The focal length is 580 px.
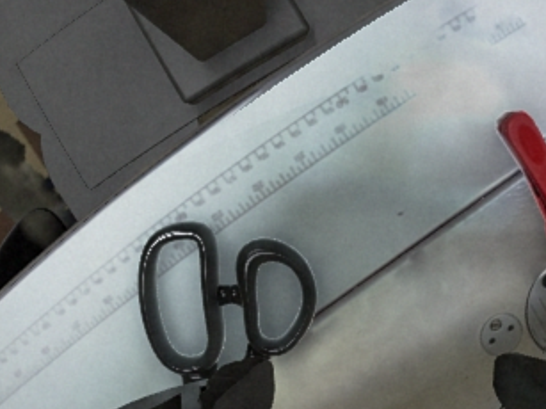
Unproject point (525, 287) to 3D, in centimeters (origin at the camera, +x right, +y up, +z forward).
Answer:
(13.9, -4.5, 29.7)

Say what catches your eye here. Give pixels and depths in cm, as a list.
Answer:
- black scissors (205,365): 28.8 cm

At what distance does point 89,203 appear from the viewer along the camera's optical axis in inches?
37.60

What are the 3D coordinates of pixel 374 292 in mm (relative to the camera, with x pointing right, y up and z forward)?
(53, -46, 297)

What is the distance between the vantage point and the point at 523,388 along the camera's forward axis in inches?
3.74

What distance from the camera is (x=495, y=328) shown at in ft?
0.985

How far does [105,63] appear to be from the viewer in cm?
92.0

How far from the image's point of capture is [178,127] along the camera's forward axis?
935 mm

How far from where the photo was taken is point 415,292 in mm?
297

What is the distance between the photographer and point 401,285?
0.973ft

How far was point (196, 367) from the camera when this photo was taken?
0.945 ft
